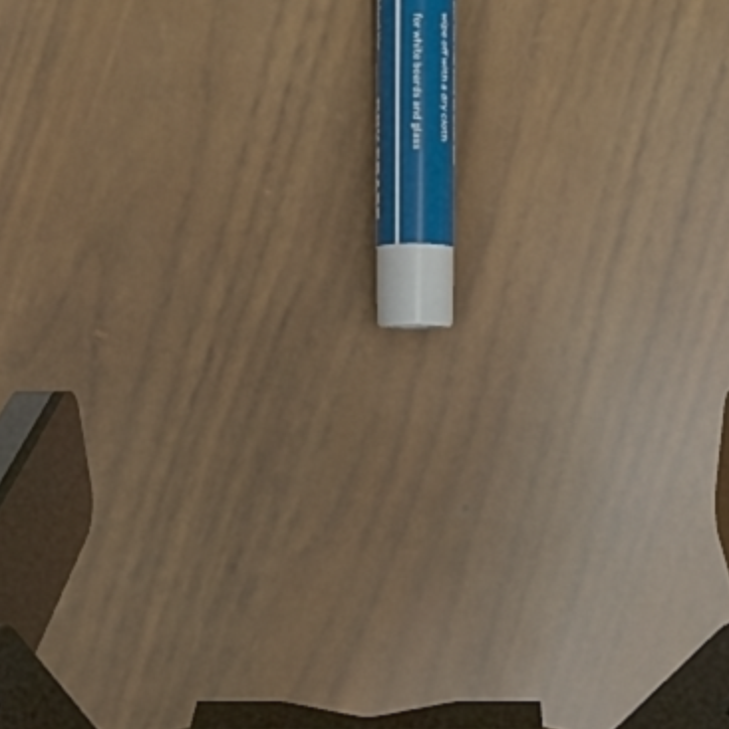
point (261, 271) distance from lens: 0.320 m.
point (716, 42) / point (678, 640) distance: 0.146 m.
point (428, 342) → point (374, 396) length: 0.018 m.
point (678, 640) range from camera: 0.309 m.
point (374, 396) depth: 0.317 m.
